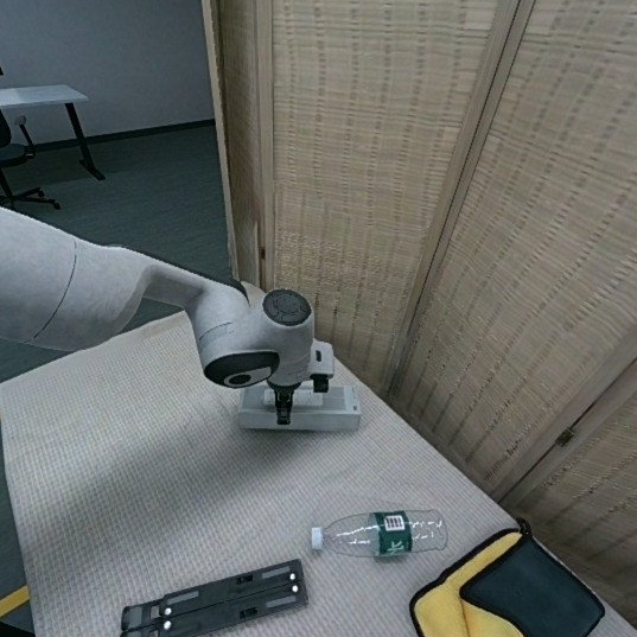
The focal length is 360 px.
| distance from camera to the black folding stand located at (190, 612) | 0.525m |
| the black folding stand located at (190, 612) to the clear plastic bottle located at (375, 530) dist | 0.306m |
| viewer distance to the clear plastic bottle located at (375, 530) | 0.590m |
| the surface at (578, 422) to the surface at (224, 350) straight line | 0.637m |
